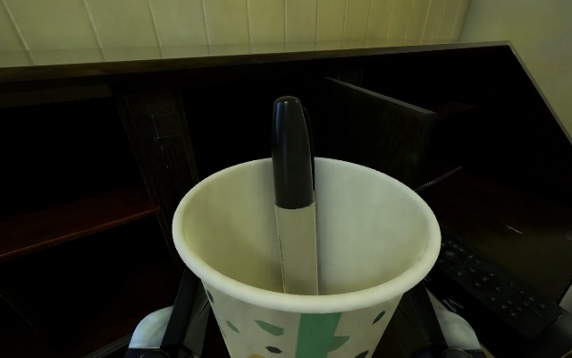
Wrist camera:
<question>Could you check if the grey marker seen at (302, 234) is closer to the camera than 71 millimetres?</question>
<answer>no</answer>
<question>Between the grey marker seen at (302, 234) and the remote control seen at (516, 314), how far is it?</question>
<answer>235 millimetres</answer>
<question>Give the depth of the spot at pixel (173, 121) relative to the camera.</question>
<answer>197 millimetres</answer>
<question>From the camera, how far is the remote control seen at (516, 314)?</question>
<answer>212 millimetres</answer>
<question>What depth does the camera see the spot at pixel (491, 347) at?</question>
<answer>212 millimetres</answer>
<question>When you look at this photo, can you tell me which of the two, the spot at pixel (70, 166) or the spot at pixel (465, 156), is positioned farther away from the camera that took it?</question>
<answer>the spot at pixel (465, 156)</answer>
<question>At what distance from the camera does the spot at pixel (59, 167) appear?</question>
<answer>287 millimetres</answer>
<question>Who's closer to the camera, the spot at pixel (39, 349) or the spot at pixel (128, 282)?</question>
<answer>the spot at pixel (39, 349)</answer>
